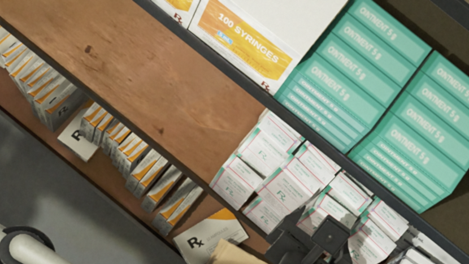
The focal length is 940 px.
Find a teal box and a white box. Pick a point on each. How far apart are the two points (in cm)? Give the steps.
Teal box: pixel (363, 31), depth ≈ 124.6 cm
White box: pixel (266, 156), depth ≈ 149.7 cm
Gap across the image ≈ 18.2 cm
Depth gap = 149.7 − 124.6 = 25.1 cm
Total distance = √(gap across the image² + depth gap²) = √(18.2² + 25.1²) = 31.0 cm
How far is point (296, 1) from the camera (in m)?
1.20
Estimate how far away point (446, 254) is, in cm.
159.5
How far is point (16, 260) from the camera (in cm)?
120.7
